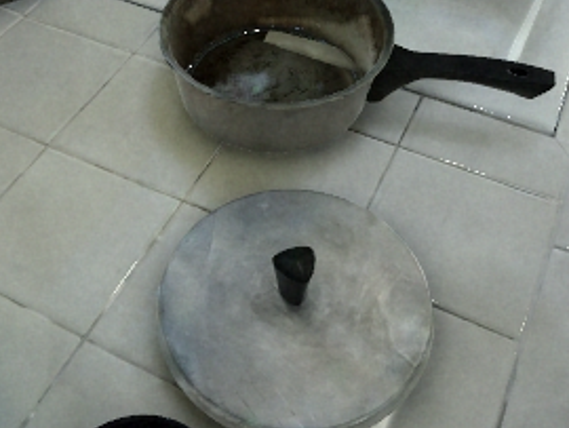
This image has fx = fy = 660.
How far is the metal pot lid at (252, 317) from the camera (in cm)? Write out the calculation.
Physical span ≈ 15.2 cm
Opposite edges: (155, 317), (433, 317)
Apparent span = 433 − 155 = 278 px
Depth = focal length × physical span ÷ apparent span = 660 × 15.2 ÷ 278 = 36.1 cm
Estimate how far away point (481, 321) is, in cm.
38.5
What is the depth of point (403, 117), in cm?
48.6
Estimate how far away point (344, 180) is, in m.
0.45
